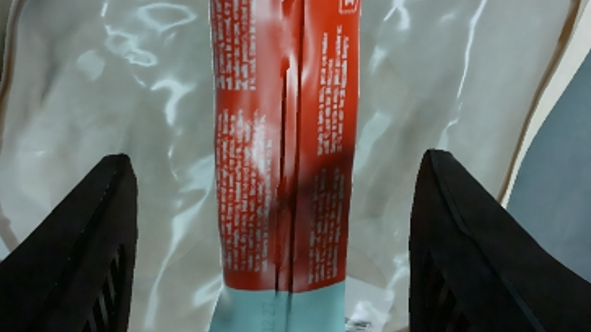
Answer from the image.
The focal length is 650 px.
Query: So which is further, the spot at pixel (x=238, y=285) or the spot at pixel (x=590, y=80)?
A) the spot at pixel (x=590, y=80)
B) the spot at pixel (x=238, y=285)
Result: A
Query: Where along the depth axis is the spot at pixel (x=259, y=160), counting from the camera?
A) 0.070 m
B) 0.038 m
C) 0.129 m
Result: C
Query: Who is nearer to the camera, the spot at pixel (x=272, y=228) or the spot at pixel (x=85, y=223)?
A) the spot at pixel (x=85, y=223)
B) the spot at pixel (x=272, y=228)
Result: A
Query: Say the depth of the spot at pixel (x=321, y=300).
A) 0.446 m
B) 0.251 m
C) 0.141 m
Result: C
Query: Could you work out the distance between the spot at pixel (x=15, y=311) and the spot at pixel (x=321, y=300)?
A) 0.085 m
B) 0.053 m
Result: A
